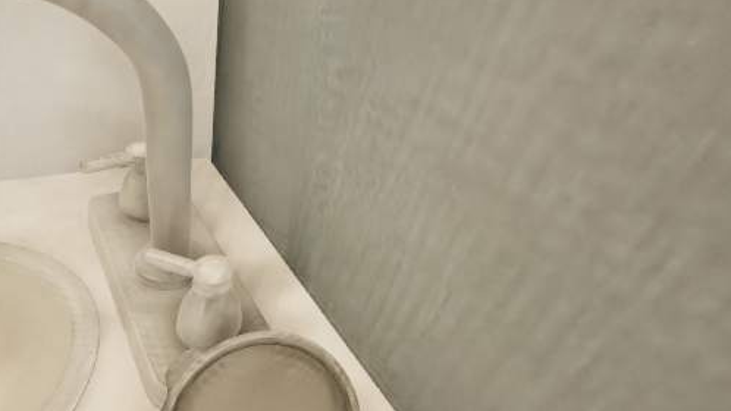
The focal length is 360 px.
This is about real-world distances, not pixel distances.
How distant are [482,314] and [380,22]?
0.124 meters

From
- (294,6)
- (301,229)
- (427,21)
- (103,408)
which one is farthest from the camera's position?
(301,229)

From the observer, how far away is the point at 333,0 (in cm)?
16.8

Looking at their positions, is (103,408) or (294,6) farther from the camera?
(294,6)

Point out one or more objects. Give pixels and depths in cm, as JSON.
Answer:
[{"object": "tap handle", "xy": [217, 304], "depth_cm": 16.2}, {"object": "spout", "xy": [166, 74], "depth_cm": 13.5}]

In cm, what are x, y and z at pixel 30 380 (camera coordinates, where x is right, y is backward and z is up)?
(-17.7, -19.4, -9.2)

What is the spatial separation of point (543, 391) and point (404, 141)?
10.6 centimetres

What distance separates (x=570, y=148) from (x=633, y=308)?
0.159ft

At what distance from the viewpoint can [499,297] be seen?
13.3 centimetres

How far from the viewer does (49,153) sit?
0.808 ft

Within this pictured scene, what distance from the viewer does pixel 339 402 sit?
135 millimetres

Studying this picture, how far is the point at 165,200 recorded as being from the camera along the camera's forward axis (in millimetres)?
169

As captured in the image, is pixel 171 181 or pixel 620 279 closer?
pixel 620 279

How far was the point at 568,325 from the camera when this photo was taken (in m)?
0.116

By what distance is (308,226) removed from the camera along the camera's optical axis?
0.225 meters

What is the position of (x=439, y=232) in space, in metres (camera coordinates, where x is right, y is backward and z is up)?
(0.030, -0.149, -0.011)

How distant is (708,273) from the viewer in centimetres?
8.8

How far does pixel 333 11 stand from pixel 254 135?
0.114 metres
